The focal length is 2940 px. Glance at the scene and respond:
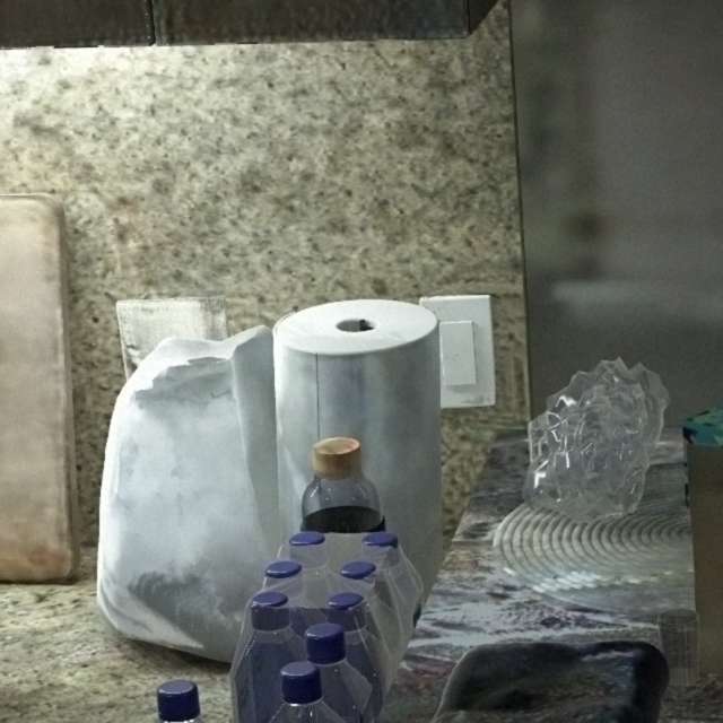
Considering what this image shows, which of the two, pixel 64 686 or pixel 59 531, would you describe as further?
pixel 59 531

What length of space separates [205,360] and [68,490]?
0.26 m

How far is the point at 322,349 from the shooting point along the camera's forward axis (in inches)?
103.94

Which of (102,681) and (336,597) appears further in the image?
(102,681)

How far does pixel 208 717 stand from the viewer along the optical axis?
2571mm

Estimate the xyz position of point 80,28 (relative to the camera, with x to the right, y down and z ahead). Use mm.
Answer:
(-236, -280, 2478)

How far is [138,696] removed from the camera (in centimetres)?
262.5

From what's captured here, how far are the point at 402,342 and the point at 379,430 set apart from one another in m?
0.08

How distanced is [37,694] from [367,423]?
0.38 meters

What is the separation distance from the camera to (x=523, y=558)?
2520 millimetres

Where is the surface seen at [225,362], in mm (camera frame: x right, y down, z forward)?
(-125, 1, 2696)

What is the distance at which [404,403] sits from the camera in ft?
8.71

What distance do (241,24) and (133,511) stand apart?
474mm

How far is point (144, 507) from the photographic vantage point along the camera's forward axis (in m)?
2.65

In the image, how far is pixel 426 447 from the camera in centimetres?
268.9

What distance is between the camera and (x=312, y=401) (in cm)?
265.6
